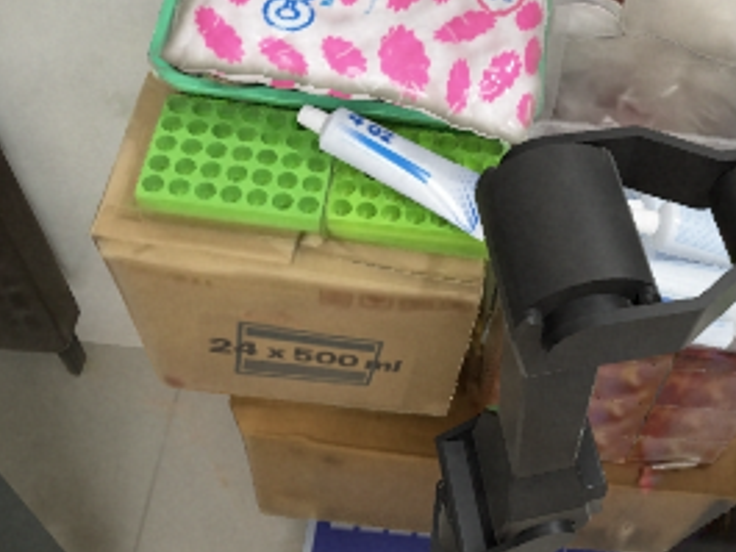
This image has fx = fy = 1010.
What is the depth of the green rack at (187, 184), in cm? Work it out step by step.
Real span ≈ 14.3 cm
Edges: (147, 154), (332, 181)
Apparent span = sqrt((332 - 147)^2 + (181 - 154)^2) = 187 px
Distance from the camera = focal length * real span / apparent span = 1010 * 14.3 / 187 = 77.2 cm
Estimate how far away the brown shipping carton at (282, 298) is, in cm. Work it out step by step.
Real span ≈ 36.1 cm
Edges: (103, 198), (452, 393)
Apparent span = sqrt((452 - 103)^2 + (393 - 198)^2) = 400 px
Distance from the camera = focal length * real span / apparent span = 1010 * 36.1 / 400 = 91.2 cm
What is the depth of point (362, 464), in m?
1.037
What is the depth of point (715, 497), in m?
1.016
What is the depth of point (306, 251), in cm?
79.2
